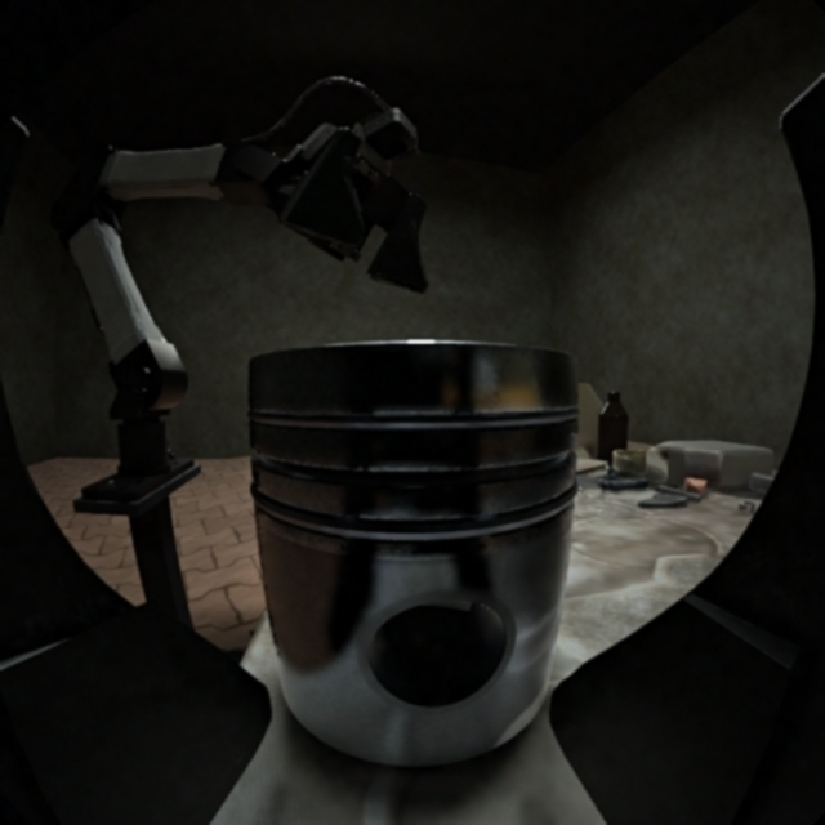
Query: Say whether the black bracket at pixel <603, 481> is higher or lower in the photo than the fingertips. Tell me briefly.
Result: The black bracket at pixel <603, 481> is higher in the photo.
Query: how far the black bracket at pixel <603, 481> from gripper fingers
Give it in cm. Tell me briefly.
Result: Approximately 37.4 centimetres.
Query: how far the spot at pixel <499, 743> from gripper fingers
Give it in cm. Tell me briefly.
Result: Approximately 4.9 centimetres.
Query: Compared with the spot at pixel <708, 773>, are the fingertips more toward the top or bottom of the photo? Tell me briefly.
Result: The fingertips are nearer the top of the photo than the spot at pixel <708, 773>.
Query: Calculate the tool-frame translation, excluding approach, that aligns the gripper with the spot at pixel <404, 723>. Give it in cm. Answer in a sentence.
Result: The gripper should go 0.1 centimetres to the left and 1.7 centimetres down.
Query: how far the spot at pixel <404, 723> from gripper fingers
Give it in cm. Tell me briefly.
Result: Approximately 1.9 centimetres.
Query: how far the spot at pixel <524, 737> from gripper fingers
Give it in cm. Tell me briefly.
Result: Approximately 5.6 centimetres.
